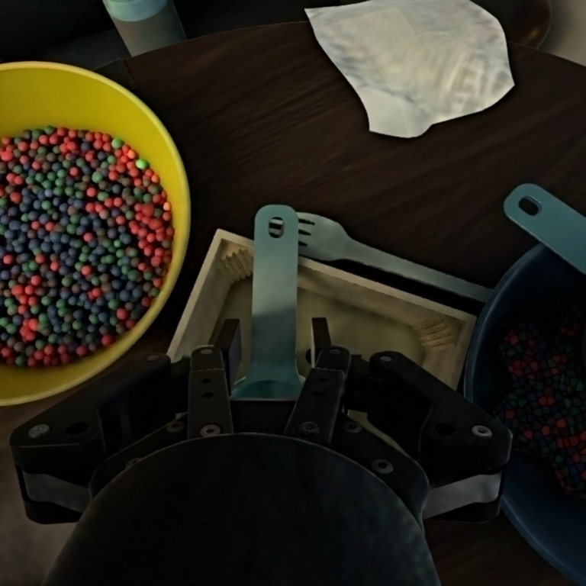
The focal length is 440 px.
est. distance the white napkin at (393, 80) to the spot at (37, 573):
36.6 centimetres.
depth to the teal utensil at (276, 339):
21.3 centimetres.
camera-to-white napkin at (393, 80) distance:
29.1 centimetres.
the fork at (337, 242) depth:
26.6 centimetres.
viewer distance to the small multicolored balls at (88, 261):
25.1 centimetres.
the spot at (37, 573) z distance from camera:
24.7 centimetres.
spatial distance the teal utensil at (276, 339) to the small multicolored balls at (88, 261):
12.2 centimetres.
